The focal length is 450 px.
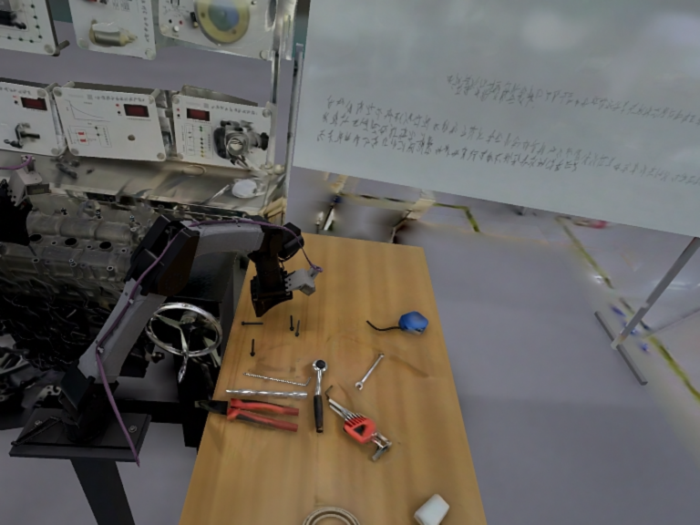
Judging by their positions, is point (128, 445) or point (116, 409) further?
point (128, 445)

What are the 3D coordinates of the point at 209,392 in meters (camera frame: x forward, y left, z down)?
(1.386, 0.435, 0.401)

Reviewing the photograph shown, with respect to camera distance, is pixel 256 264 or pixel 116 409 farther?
pixel 256 264

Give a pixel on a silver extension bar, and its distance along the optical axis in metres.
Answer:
(296, 395), 1.025 metres

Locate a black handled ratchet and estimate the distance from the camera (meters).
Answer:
(319, 422), 0.971 meters

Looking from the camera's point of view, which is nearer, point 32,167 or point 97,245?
point 32,167

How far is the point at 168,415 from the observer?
1.657m

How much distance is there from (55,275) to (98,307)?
0.457 feet

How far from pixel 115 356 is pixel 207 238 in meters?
0.272

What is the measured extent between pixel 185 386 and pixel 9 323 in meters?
0.499

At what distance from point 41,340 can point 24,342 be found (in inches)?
2.03

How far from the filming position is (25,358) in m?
1.302

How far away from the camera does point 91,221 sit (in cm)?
112.7

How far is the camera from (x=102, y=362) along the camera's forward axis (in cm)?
80.5

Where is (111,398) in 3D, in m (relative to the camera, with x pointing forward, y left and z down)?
(0.786, 0.417, 0.238)

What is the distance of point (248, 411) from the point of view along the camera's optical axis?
0.967m

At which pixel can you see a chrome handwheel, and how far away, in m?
[183, 324], 1.118 m

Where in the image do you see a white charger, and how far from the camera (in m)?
[438, 507], 0.858 m

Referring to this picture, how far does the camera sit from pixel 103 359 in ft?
2.643

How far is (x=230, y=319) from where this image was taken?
4.556 feet

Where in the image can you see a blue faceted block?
[407, 323]

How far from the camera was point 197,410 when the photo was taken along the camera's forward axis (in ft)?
4.746
